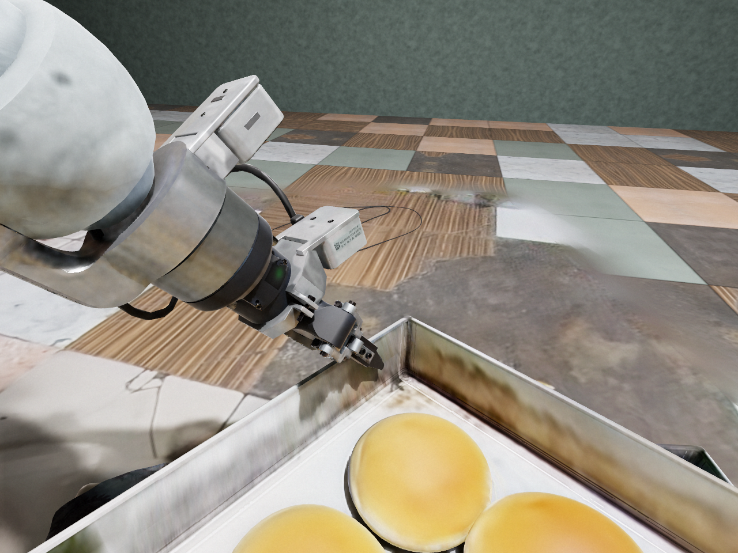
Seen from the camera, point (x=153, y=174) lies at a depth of 8.4 inches.
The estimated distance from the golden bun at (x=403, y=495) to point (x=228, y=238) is 8.1 inches.
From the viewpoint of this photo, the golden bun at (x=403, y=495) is 11.0 inches away.
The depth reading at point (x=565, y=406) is 12.4 inches.
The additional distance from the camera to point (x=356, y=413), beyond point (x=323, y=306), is 4.1 inches.
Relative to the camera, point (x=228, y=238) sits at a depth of 8.5 inches.
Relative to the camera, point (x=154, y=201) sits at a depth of 7.6 inches.
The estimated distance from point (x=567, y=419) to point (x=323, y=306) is 8.1 inches.
